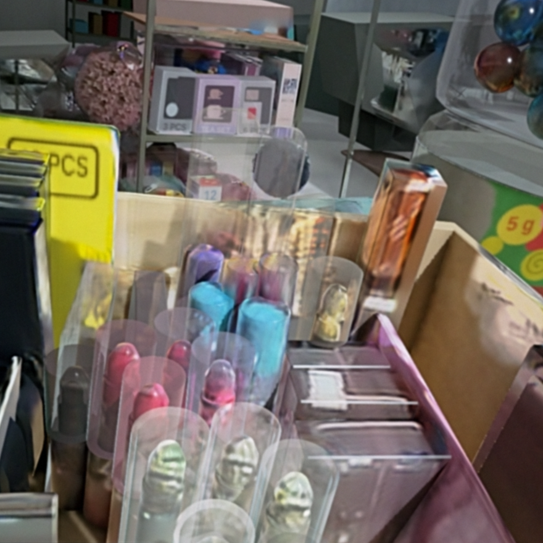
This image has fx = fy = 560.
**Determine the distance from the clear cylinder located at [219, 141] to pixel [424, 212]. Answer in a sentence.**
My estimate is 8.9 centimetres.

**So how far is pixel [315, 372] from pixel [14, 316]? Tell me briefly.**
Estimated: 10.1 centimetres.

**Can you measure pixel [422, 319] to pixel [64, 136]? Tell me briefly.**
Looks like 19.9 centimetres.

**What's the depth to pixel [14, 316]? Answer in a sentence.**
It's about 16.8 centimetres away.

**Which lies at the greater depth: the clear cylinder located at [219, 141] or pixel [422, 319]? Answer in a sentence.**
Pixel [422, 319], it's more distant.

